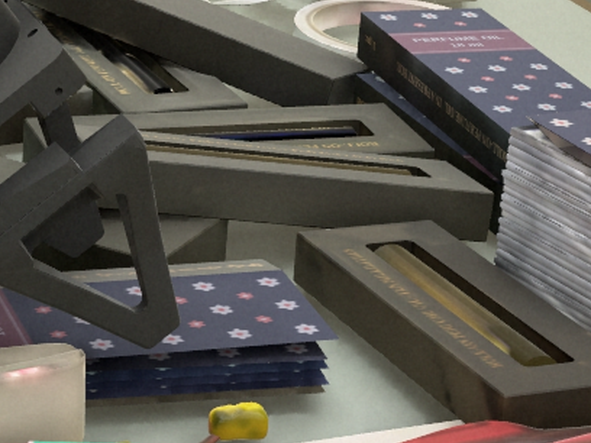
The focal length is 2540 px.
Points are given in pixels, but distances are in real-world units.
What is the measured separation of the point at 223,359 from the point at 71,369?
0.250ft

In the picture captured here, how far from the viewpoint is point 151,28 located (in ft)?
3.704

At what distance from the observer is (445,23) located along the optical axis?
1138mm

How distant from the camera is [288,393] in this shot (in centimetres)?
87.1

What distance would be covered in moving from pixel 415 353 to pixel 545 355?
0.155 feet

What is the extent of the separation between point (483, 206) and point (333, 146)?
0.084 m

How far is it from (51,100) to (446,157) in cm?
30.2

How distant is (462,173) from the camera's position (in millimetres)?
1029

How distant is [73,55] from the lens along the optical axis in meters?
1.133

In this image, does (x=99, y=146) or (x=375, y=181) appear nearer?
(x=99, y=146)

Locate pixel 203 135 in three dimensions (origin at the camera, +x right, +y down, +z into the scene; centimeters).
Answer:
(-3.8, -3.6, 105.1)

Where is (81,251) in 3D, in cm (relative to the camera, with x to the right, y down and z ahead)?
(-7.7, 1.1, 91.7)

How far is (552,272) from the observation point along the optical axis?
3.003 ft

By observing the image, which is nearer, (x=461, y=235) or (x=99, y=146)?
(x=99, y=146)

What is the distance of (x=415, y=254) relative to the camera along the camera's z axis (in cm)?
96.2

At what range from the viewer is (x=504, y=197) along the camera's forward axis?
93.1cm

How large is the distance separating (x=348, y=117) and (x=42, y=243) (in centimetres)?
19.2

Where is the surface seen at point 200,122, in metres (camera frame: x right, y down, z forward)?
(-0.040, -0.042, 1.066)

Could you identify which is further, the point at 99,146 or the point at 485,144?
the point at 485,144

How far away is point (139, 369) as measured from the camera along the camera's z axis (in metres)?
0.857

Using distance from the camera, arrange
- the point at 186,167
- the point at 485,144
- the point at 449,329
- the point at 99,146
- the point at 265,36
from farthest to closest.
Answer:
the point at 265,36, the point at 485,144, the point at 186,167, the point at 449,329, the point at 99,146

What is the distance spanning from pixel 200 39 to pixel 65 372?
349 mm

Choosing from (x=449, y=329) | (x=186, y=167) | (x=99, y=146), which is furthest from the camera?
(x=186, y=167)
